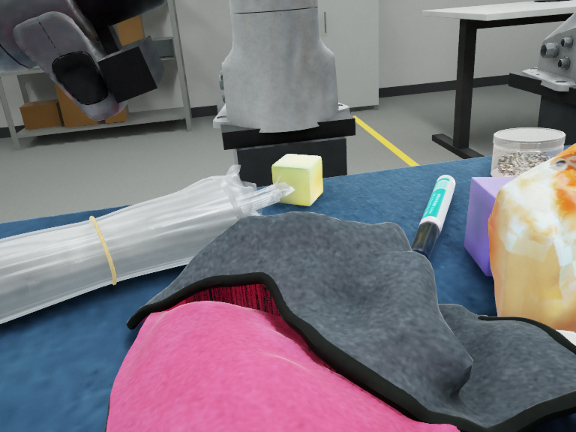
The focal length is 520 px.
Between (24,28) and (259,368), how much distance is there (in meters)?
0.232

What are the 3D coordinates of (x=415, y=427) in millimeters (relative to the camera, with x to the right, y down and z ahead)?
(45, 74, 182)

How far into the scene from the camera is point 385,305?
0.220m

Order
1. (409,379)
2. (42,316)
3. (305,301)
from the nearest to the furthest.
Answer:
1. (409,379)
2. (305,301)
3. (42,316)

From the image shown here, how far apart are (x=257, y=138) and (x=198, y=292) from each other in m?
0.415

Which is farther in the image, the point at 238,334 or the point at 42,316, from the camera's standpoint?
the point at 42,316

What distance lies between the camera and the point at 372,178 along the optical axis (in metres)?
0.508

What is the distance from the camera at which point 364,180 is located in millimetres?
506

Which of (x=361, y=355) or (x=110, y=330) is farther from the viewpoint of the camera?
(x=110, y=330)

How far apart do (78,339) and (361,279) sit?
0.173m

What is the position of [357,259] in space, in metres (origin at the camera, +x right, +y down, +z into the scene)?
(0.033, 0.021, 0.244)

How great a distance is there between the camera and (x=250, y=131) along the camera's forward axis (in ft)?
2.121

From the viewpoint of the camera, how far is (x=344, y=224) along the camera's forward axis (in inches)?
10.00

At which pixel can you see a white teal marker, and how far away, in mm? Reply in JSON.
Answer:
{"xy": [442, 186], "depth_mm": 431}

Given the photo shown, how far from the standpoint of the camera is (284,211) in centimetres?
45.0

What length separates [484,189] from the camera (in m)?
0.325

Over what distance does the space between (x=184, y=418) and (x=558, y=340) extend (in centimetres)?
16.3

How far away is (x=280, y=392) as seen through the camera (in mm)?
166
